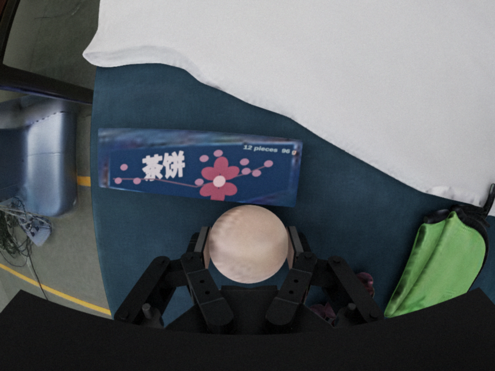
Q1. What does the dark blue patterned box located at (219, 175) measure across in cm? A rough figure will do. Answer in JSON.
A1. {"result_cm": 5}

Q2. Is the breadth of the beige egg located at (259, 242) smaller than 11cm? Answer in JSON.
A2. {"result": true}

